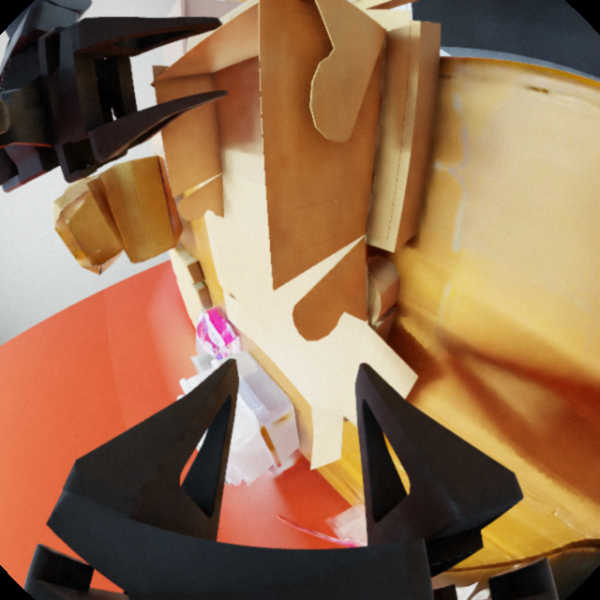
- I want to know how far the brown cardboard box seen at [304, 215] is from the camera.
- 9.3cm
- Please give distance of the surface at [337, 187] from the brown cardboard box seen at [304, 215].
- 1.8cm
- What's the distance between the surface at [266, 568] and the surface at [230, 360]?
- 8.1cm
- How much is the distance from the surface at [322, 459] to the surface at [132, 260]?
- 45.2cm
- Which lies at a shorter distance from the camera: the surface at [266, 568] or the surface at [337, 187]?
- the surface at [266, 568]
